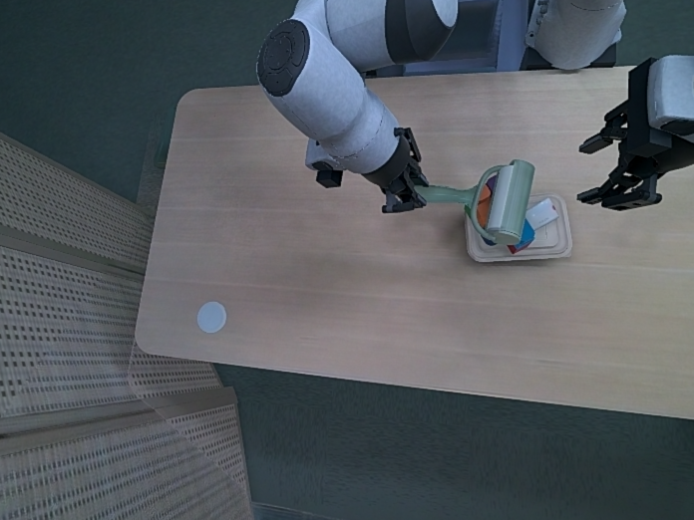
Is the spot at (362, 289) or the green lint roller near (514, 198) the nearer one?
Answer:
Between the green lint roller near (514, 198) and the spot at (362, 289), the nearer to the camera turns out to be the green lint roller near (514, 198).
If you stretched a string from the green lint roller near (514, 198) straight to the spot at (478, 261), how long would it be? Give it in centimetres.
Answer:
The real-world distance between the green lint roller near (514, 198) and the spot at (478, 261) is approximately 27.6 centimetres.
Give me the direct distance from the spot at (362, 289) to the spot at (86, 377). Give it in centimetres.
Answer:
Going straight from the spot at (362, 289) to the spot at (86, 377) covers 70.3 centimetres.
